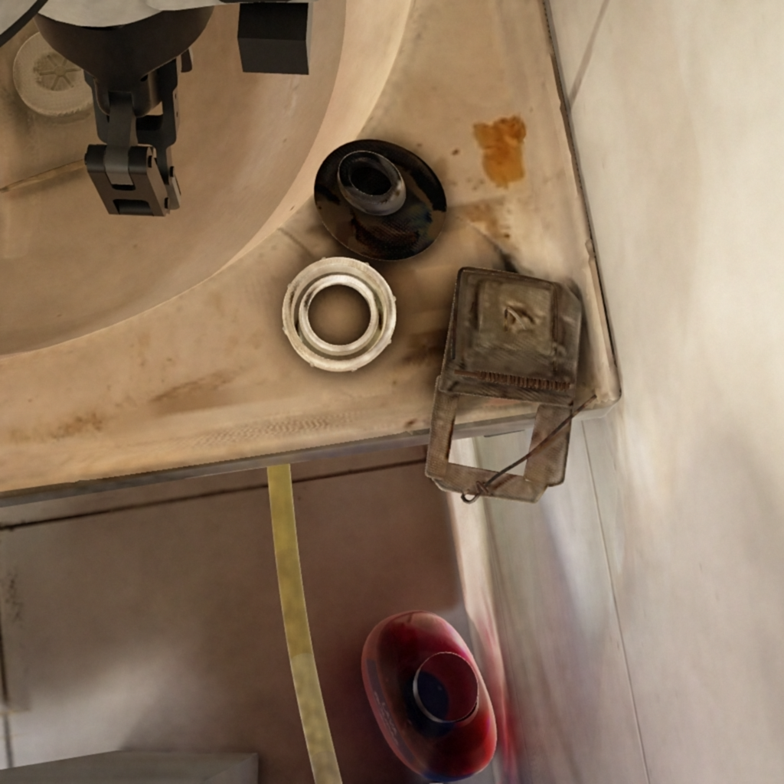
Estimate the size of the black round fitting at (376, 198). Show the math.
True span: about 6.1 cm
Opposite edges: (318, 169), (441, 230)
Span in pixels = sqrt((441 - 318)^2 + (230 - 169)^2) = 137 px
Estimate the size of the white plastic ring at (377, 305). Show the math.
True span: about 4.9 cm
Opposite edges: (298, 354), (378, 274)
Span in pixels = sqrt((378 - 298)^2 + (354 - 274)^2) = 113 px
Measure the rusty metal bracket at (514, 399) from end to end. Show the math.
True span: about 9.7 cm
Opposite edges: (495, 498), (538, 278)
Span in pixels = sqrt((538 - 495)^2 + (498 - 278)^2) = 224 px
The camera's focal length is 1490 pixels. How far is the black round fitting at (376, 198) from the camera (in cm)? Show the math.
Distance = focal length * true span / span in pixels = 1490 * 6.1 / 137 = 66.3 cm
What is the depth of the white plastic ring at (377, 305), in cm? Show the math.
Distance = focal length * true span / span in pixels = 1490 * 4.9 / 113 = 64.6 cm
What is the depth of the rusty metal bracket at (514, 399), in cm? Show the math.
Distance = focal length * true span / span in pixels = 1490 * 9.7 / 224 = 64.5 cm
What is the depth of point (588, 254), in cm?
64.1
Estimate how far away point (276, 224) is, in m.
0.762
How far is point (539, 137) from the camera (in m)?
0.664
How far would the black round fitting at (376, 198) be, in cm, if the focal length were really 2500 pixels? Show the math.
Distance = focal length * true span / span in pixels = 2500 * 6.1 / 137 = 111.3 cm
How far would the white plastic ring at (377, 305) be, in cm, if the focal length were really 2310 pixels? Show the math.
Distance = focal length * true span / span in pixels = 2310 * 4.9 / 113 = 100.2 cm
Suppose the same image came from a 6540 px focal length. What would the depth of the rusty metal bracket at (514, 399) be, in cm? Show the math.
Distance = focal length * true span / span in pixels = 6540 * 9.7 / 224 = 283.2 cm
